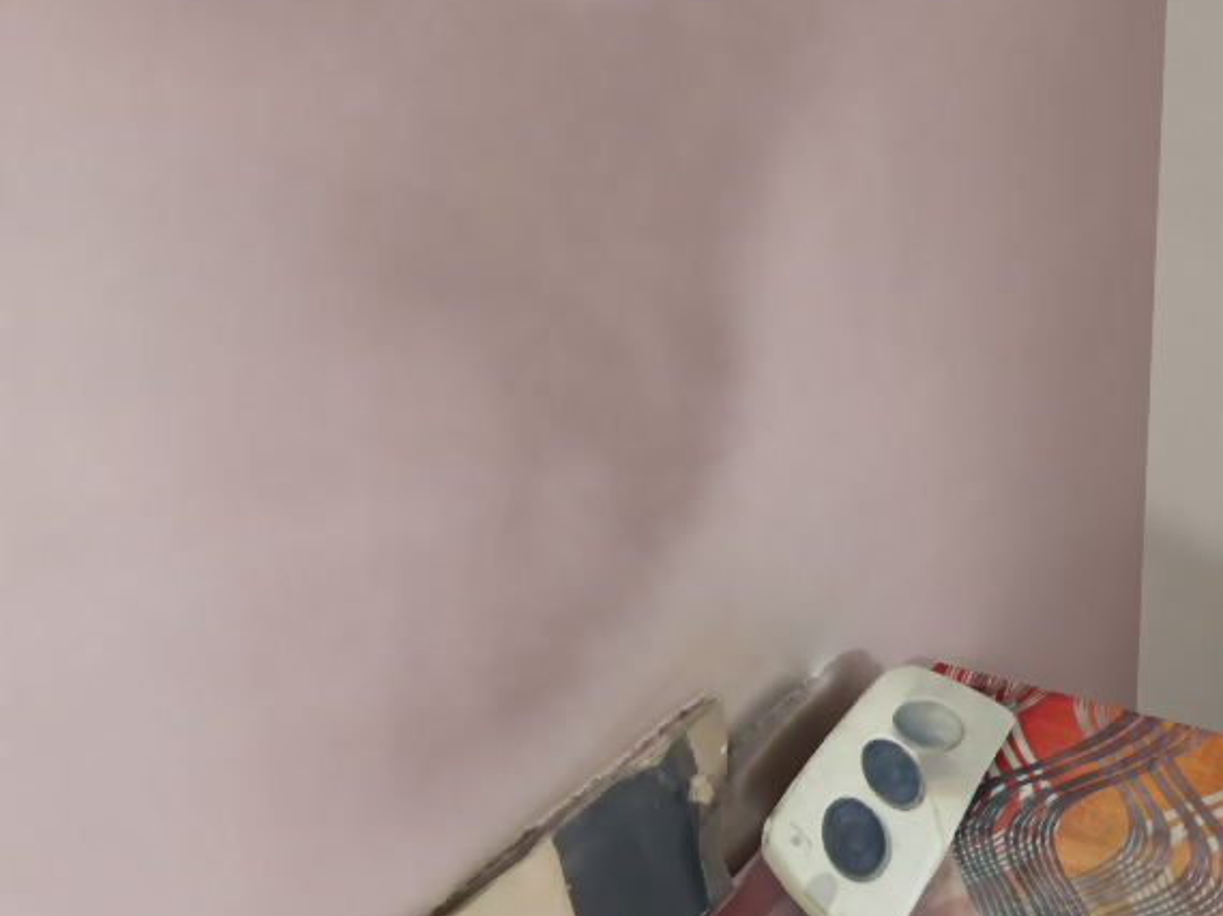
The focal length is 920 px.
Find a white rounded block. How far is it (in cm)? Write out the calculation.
Pixel: (859, 872)
Edge pixels: (809, 760), (950, 842)
Apparent span = √((950 − 809)² + (842 − 760)²) = 163 px
Physical span ≈ 9.7 cm
Distance from the camera = focal length × physical span ÷ apparent span = 920 × 9.7 ÷ 163 = 54.7 cm
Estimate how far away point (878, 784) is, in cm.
57.5
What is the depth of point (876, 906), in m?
0.512
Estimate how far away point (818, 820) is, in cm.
53.7
